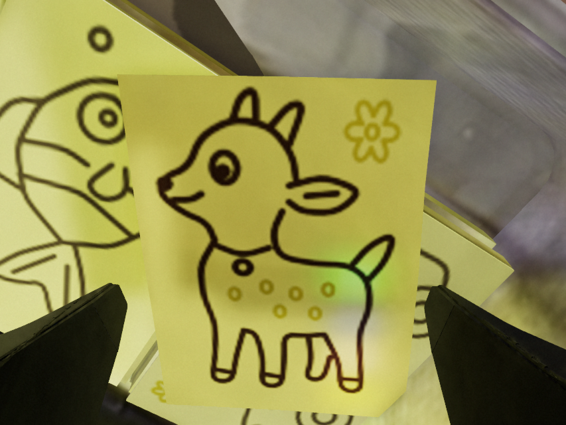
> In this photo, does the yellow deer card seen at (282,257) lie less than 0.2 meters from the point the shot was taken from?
Yes
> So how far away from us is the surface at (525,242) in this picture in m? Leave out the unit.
0.16
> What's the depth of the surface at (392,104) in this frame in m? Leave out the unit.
0.14
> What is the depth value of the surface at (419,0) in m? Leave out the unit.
0.11
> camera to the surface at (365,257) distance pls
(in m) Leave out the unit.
0.16
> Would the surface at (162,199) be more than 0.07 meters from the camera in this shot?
Yes
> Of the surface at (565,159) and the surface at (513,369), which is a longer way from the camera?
surface at (565,159)
